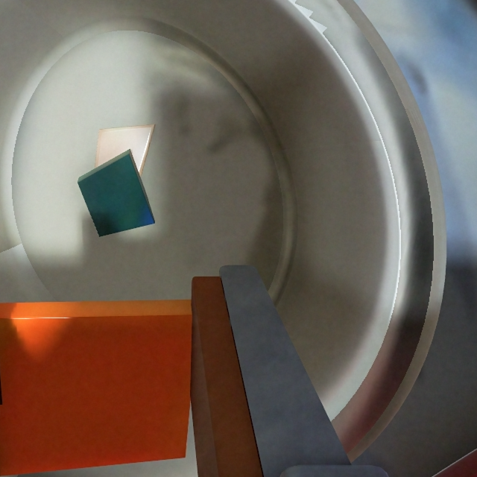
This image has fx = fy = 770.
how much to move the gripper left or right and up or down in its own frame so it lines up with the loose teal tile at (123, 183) The alignment correction needed for the loose teal tile at (123, 183) in the end effector's frame is 0.001 m right and 0.010 m down.
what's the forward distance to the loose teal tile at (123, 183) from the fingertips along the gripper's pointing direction The gripper's remaining advance to be level with the loose teal tile at (123, 183) is 0.084 m.
